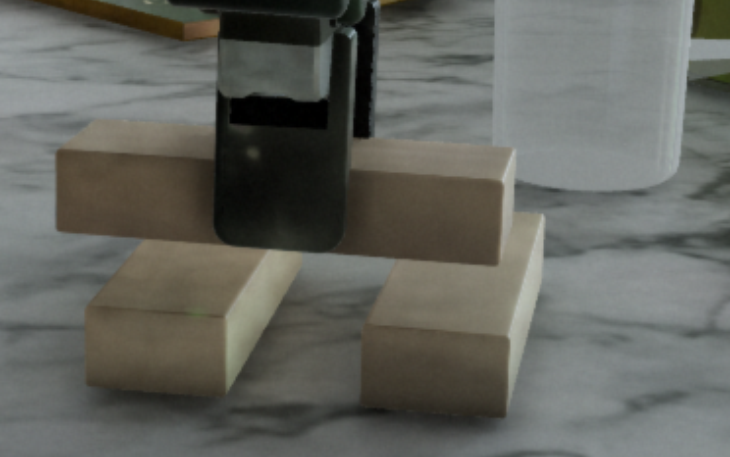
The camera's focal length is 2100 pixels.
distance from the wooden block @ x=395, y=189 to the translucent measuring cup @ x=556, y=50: 5.7 inches.
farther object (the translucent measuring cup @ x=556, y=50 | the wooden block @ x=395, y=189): The translucent measuring cup.
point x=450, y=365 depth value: 13.7 inches.
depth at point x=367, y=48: 14.2 inches.
